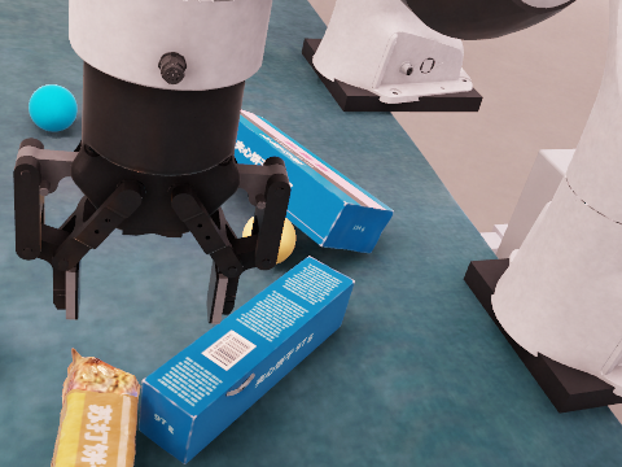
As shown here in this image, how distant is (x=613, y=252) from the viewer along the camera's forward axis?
0.626 m

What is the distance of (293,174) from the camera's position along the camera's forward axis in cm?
74.1

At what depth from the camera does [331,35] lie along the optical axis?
1.045m

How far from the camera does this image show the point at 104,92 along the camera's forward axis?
34.6cm

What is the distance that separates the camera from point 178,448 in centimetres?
54.4

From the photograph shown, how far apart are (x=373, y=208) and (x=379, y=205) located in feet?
0.068

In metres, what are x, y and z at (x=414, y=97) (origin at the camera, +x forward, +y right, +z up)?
(1.045, 0.135, 0.177)

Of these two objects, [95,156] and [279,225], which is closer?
[95,156]

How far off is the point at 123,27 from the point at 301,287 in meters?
0.360

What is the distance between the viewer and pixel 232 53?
0.334 m

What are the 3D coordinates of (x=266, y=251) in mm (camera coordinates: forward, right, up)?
(433, -24, -10)

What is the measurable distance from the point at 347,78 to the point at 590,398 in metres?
0.536

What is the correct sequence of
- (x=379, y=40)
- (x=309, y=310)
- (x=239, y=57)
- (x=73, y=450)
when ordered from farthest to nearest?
(x=379, y=40), (x=309, y=310), (x=73, y=450), (x=239, y=57)

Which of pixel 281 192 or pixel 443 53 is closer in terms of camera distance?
pixel 281 192

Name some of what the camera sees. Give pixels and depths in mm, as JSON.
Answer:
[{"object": "small blue ball", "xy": [49, 114], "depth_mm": 829}, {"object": "yellow cookie pack", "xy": [103, 424], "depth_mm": 503}, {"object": "blue oreo box", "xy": [301, 299], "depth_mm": 636}]

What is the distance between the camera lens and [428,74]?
3.499 ft

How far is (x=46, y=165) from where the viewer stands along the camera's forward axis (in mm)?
388

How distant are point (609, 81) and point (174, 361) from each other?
14.97 inches
